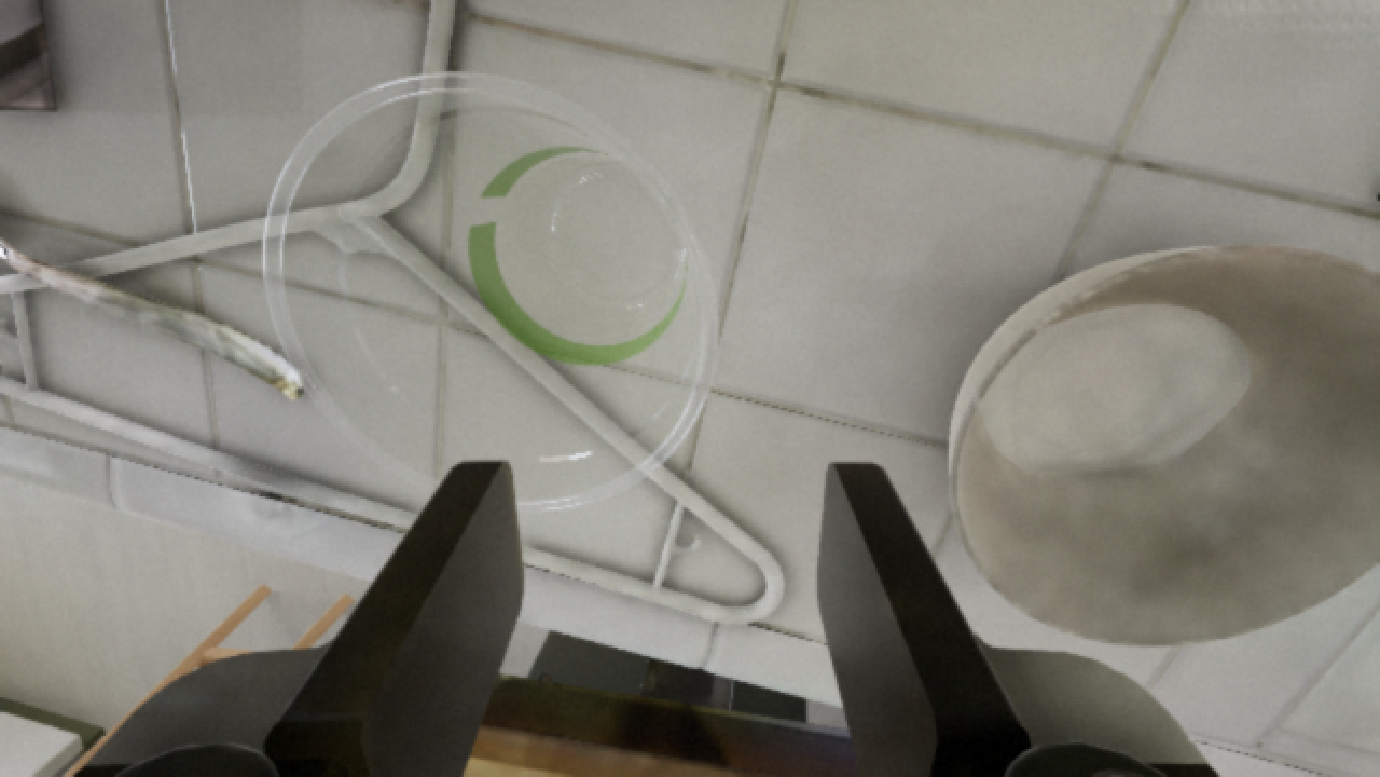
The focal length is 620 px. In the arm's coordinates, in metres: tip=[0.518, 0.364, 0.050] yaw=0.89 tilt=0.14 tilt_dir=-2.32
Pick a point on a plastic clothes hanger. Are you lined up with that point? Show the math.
Plastic clothes hanger: at (397, 519)
Where the gripper would land: (713, 374)
Error right in the picture ~ -0.156 m
Error up in the picture ~ -0.122 m
Picture right, in the arm's axes = (cos(yaw), sin(yaw)) = (cos(0.89), sin(0.89)) = (0.629, 0.777)
Picture up, in the arm's axes = (-sin(yaw), cos(yaw)) = (-0.777, 0.629)
Move = error right * picture right + error up * picture up = -0.156 * (0.629, 0.777) + (-0.122) * (-0.777, 0.629) = (-0.003, -0.198) m
New position = tip + move = (0.518, 0.364) + (-0.003, -0.198) = (0.515, 0.166) m
Length of the move = sqrt((-0.003)**2 + (-0.198)**2) = 0.198 m
Lined up (within 0.02 m)? 0.198 >= 0.02, so no
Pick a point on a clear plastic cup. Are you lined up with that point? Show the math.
Clear plastic cup: at (486, 324)
Where the gripper would land: (713, 374)
Error right in the picture ~ -0.078 m
Error up in the picture ~ -0.010 m, ignoring height (the point only appears above the landing spot because of the viewpoint)
Picture right, in the arm's axes = (cos(yaw), sin(yaw)) = (cos(0.89), sin(0.89)) = (0.629, 0.777)
Picture up, in the arm's axes = (-sin(yaw), cos(yaw)) = (-0.777, 0.629)
Move = error right * picture right + error up * picture up = -0.078 * (0.629, 0.777) + (-0.010) * (-0.777, 0.629) = (-0.041, -0.067) m
New position = tip + move = (0.518, 0.364) + (-0.041, -0.067) = (0.477, 0.297) m
Length of the move = sqrt((-0.041)**2 + (-0.067)**2) = 0.079 m
Lined up (within 0.02 m)? 0.079 >= 0.02, so no
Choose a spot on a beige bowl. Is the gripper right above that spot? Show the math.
Beige bowl: at (1141, 428)
Where the gripper would land: (713, 374)
Error right in the picture ~ 0.148 m
Error up in the picture ~ -0.054 m
Picture right, in the arm's axes = (cos(yaw), sin(yaw)) = (cos(0.89), sin(0.89)) = (0.629, 0.777)
Picture up, in the arm's axes = (-sin(yaw), cos(yaw)) = (-0.777, 0.629)
Move = error right * picture right + error up * picture up = 0.148 * (0.629, 0.777) + (-0.054) * (-0.777, 0.629) = (0.135, 0.081) m
New position = tip + move = (0.518, 0.364) + (0.135, 0.081) = (0.653, 0.445) m
Length of the move = sqrt(0.135**2 + 0.081**2) = 0.157 m
Lined up (within 0.02 m)? 0.157 >= 0.02, so no
